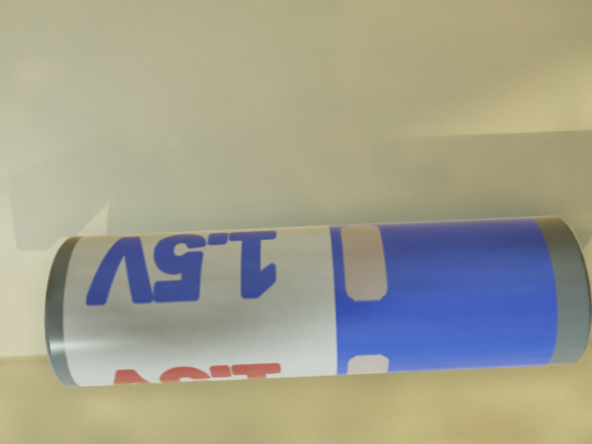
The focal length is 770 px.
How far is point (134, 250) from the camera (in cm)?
7.0
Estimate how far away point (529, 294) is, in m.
0.067
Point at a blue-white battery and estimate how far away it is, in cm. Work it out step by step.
Location: (275, 309)
Edges: (44, 312), (590, 288)
Span in the image = √((590 − 44)² + (312 − 288)²) = 547 px
Real span ≈ 4.8 cm
Depth = focal length × real span / span in the image = 770 × 4.8 / 547 = 6.8 cm
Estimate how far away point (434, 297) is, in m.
0.067
